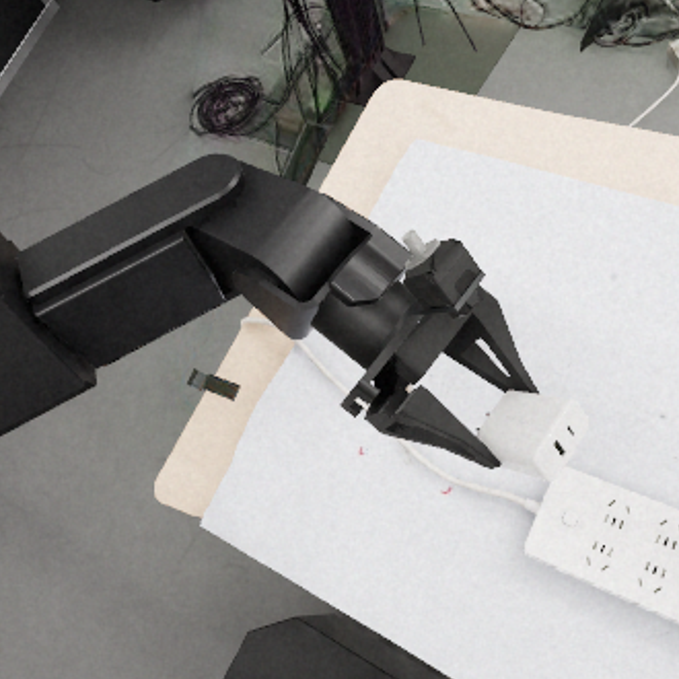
Camera-to-white power strip near <624, 546> range? 46.8 centimetres
Give the depth of the spot at pixel <303, 161> relative to the camera. 158.9 centimetres
Depth estimate for the spot at pixel <435, 29>, please. 166.5 centimetres
Depth of the white usb wall charger near <521, 443> from the viewer? 33.5 centimetres
How far is the spot at pixel <433, 482> located from the white power strip near <624, 546>? 17.9 centimetres
Relative to the spot at pixel <655, 361>, how far back does the spot at pixel <11, 667> sit? 71.9 centimetres
In this picture, how far from the camera is the spot at pixel <138, 385>? 148.7 centimetres
